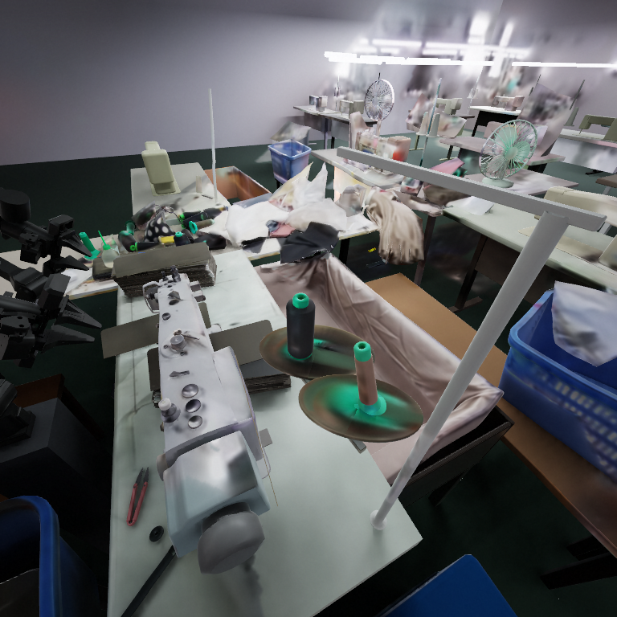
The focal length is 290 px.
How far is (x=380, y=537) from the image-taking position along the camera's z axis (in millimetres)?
539

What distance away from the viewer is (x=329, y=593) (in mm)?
481

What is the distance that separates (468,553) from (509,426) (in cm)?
66.5

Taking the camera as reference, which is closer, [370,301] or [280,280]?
[370,301]

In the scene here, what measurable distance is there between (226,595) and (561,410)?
103.1 centimetres

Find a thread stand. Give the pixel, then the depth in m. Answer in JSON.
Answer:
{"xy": [553, 213], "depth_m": 0.173}

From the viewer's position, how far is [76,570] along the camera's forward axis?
2.074ft

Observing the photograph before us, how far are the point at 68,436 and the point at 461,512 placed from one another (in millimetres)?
1422

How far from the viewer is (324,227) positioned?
5.055 feet

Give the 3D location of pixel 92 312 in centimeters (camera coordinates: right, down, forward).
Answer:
(-157.1, 3.2, 214.0)

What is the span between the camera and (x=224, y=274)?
120.5 cm

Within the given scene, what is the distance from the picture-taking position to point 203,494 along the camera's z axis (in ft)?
1.29

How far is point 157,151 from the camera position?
5.818 feet

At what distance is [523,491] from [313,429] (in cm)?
119.7

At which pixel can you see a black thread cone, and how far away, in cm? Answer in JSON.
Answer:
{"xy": [296, 307], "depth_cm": 45.3}

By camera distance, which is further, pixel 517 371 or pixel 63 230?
pixel 517 371

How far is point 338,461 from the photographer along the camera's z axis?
2.104 ft

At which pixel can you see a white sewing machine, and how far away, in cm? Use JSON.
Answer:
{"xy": [202, 482], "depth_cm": 40.6}

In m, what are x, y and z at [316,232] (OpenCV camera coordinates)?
(0.044, -0.395, 1.528)
